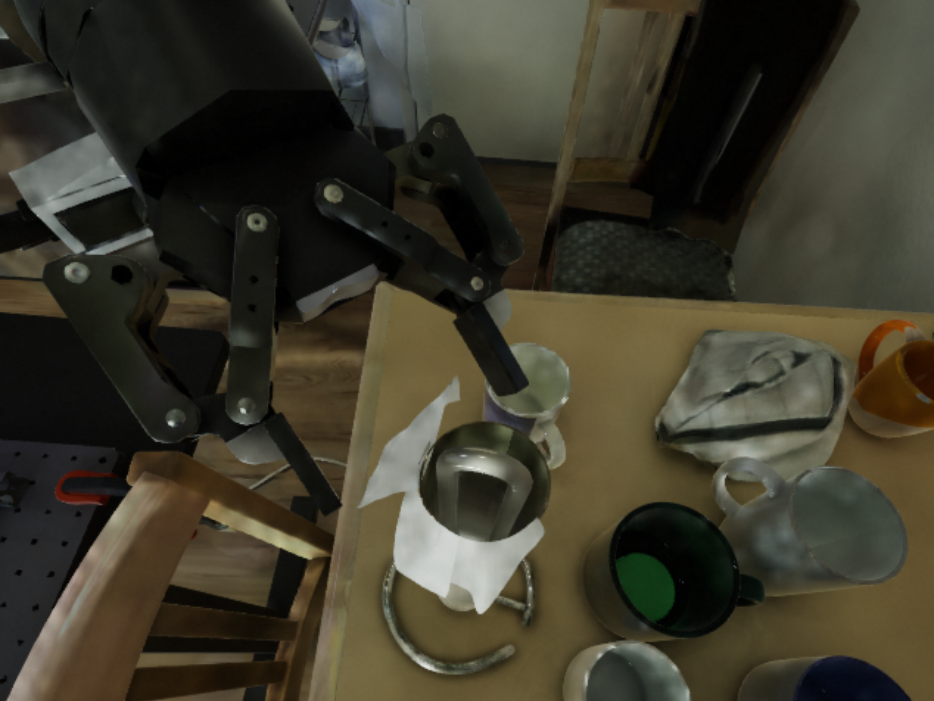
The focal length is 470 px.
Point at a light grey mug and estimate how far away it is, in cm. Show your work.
Position in the image: (847, 544)
Edges: (805, 471), (818, 591)
Apparent size = √((818 - 805)² + (591 - 471)²) = 121 px
Real size ≈ 9.3 cm
Depth = focal length × real size / apparent size = 470 × 9.3 / 121 = 36.1 cm
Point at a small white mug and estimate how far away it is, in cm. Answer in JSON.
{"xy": [620, 679], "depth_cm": 39.2}
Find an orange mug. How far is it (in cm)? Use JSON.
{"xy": [896, 407], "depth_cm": 46.5}
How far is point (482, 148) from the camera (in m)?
1.82
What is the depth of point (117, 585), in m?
0.32
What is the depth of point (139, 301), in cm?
13.8
